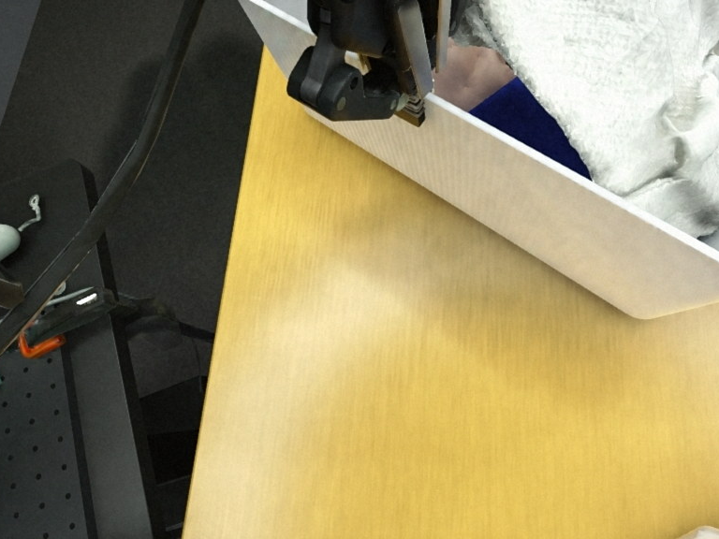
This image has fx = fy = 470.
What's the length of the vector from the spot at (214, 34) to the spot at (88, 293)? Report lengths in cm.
168.9 cm
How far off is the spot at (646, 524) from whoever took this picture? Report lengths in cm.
32.2 cm
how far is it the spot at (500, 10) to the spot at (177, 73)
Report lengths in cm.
18.8 cm
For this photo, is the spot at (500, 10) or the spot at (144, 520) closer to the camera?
the spot at (500, 10)
